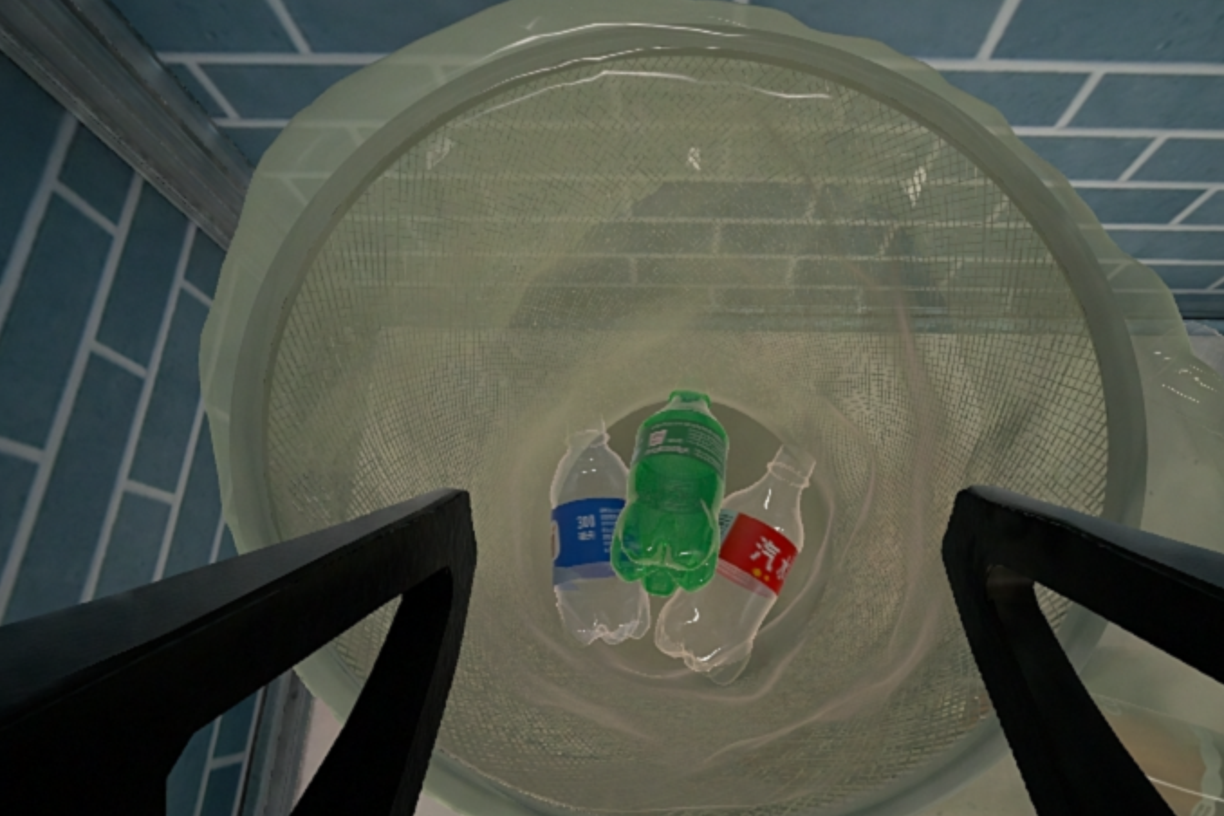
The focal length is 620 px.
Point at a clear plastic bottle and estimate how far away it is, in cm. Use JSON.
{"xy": [704, 639], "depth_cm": 35.9}
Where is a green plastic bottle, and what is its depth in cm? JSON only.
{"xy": [663, 533], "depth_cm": 34.5}
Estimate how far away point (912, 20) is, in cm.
29.4
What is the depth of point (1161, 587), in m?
0.059
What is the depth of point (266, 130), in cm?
36.2
